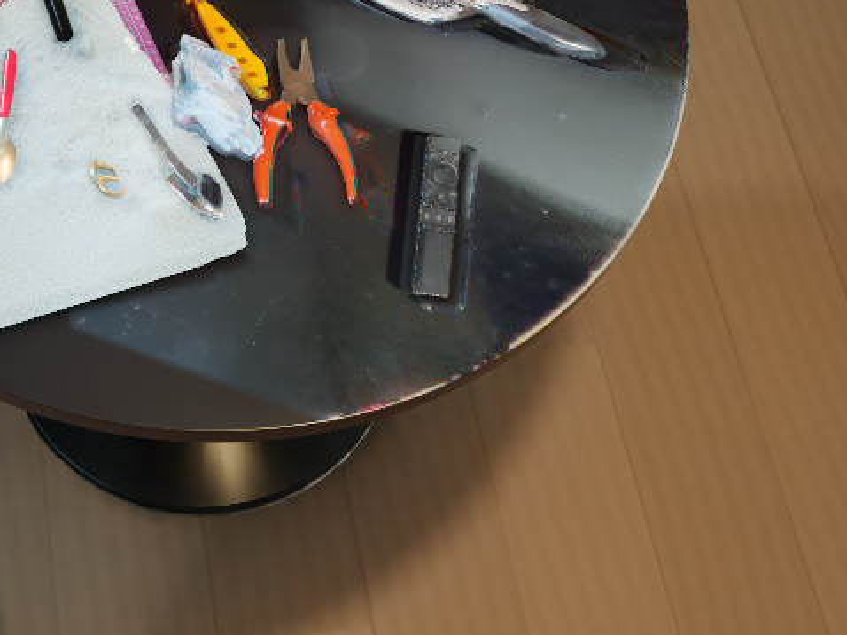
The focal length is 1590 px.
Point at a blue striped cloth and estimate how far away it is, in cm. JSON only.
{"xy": [215, 82], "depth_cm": 139.0}
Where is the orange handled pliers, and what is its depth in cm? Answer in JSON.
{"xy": [280, 123], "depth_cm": 140.4}
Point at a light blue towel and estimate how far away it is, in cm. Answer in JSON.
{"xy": [149, 229], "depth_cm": 134.8}
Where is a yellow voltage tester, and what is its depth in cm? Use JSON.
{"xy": [247, 55], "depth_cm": 143.4}
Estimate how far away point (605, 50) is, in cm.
147.7
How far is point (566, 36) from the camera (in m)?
1.476
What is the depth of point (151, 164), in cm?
137.7
